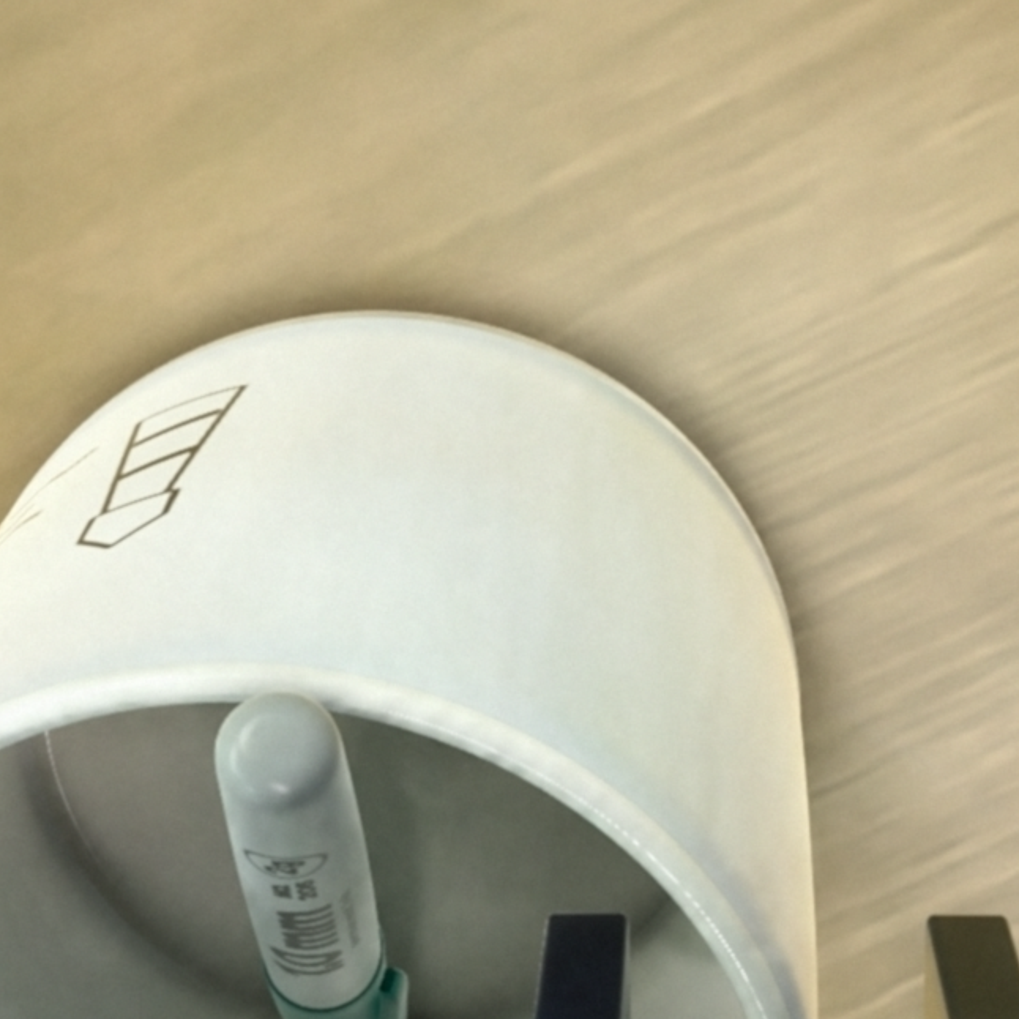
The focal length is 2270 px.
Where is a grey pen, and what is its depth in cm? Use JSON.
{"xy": [300, 936], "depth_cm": 19.8}
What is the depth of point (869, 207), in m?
0.266
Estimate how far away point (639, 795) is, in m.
0.175
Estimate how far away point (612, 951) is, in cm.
19.4
